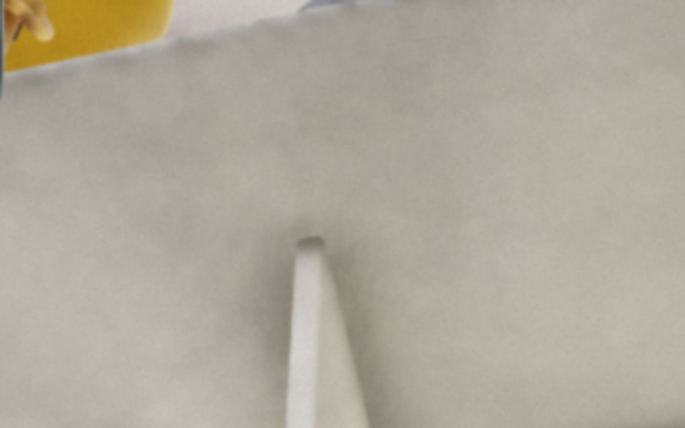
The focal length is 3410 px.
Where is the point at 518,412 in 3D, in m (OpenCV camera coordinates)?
(0.020, 0.022, 0.388)

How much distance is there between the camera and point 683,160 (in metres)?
0.375

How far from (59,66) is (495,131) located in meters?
0.048

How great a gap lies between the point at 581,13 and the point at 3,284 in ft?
0.235

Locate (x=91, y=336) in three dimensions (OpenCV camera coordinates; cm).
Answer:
(-2.8, 1.4, 38.5)

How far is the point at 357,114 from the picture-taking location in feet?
1.223

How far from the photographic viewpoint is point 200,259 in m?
0.381

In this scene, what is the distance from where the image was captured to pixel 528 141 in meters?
0.374

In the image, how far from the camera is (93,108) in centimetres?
37.3

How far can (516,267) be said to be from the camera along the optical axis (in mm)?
380

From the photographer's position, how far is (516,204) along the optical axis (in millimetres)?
377

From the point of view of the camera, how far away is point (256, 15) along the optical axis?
0.556 m

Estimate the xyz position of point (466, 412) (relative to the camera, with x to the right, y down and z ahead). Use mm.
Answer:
(14, 22, 388)

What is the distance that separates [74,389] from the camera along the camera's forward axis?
388mm
